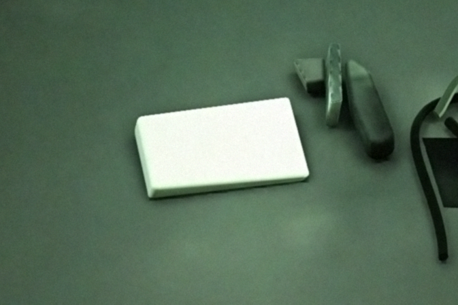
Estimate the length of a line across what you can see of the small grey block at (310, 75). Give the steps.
True size ~ 1.8 cm
Edges: (298, 76), (325, 75)
Size in the image = sqrt((325 - 298)**2 + (76 - 75)**2) = 27 px
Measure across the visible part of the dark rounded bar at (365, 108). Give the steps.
True size ~ 2.2 cm
Edges: (350, 115), (382, 102)
Size in the image = sqrt((382 - 350)**2 + (115 - 102)**2) = 35 px
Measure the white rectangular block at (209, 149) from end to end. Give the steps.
True size ~ 9.8 cm
Edges: (140, 159), (299, 138)
Size in the image = sqrt((299 - 140)**2 + (159 - 138)**2) = 160 px
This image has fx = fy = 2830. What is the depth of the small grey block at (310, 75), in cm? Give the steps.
Depth = focal length * true size / size in the image = 2830 * 1.8 / 27 = 188.7 cm
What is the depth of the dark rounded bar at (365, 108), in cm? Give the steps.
Depth = focal length * true size / size in the image = 2830 * 2.2 / 35 = 177.9 cm
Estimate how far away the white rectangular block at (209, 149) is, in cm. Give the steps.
Depth = focal length * true size / size in the image = 2830 * 9.8 / 160 = 173.3 cm
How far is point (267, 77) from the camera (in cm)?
179.6
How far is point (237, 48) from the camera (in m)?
1.82
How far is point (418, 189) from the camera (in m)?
1.71
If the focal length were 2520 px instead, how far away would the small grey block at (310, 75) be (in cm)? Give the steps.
Depth = focal length * true size / size in the image = 2520 * 1.8 / 27 = 168.0 cm
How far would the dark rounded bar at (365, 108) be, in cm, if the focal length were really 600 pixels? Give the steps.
Depth = focal length * true size / size in the image = 600 * 2.2 / 35 = 37.7 cm
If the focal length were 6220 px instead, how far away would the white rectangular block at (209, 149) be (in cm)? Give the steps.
Depth = focal length * true size / size in the image = 6220 * 9.8 / 160 = 381.0 cm
